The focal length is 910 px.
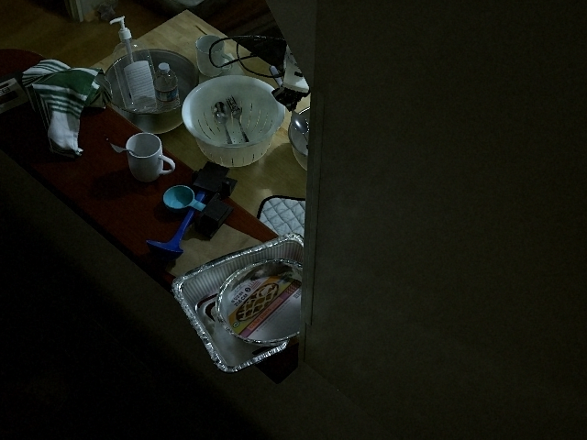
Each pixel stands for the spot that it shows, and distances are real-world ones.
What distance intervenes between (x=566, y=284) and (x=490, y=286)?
0.14 metres

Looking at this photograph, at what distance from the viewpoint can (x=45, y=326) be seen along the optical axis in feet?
8.70

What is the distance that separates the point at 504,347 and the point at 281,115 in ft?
3.79

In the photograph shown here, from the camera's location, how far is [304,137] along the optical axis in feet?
7.88

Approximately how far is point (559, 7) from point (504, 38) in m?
0.09

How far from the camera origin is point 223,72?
2672 millimetres

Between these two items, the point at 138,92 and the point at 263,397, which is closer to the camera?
the point at 263,397

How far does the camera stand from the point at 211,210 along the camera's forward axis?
2.08 m

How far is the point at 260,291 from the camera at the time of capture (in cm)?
198.1

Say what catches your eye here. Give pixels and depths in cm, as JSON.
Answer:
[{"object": "blue plastic scoop", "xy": [212, 182], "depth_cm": 213.6}, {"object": "green striped towel", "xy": [73, 86], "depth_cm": 217.8}]

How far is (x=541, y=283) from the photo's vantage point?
3.911 feet

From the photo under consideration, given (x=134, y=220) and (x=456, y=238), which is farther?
(x=134, y=220)

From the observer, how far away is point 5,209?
2.84 meters

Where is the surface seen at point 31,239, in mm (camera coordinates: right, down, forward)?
(-809, 61, 2829)

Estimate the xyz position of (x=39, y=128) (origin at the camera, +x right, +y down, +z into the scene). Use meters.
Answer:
(-0.636, -0.229, 2.295)

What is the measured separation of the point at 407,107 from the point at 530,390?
1.593ft

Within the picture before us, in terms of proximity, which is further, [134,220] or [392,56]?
[134,220]

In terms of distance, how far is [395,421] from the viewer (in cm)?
174.4
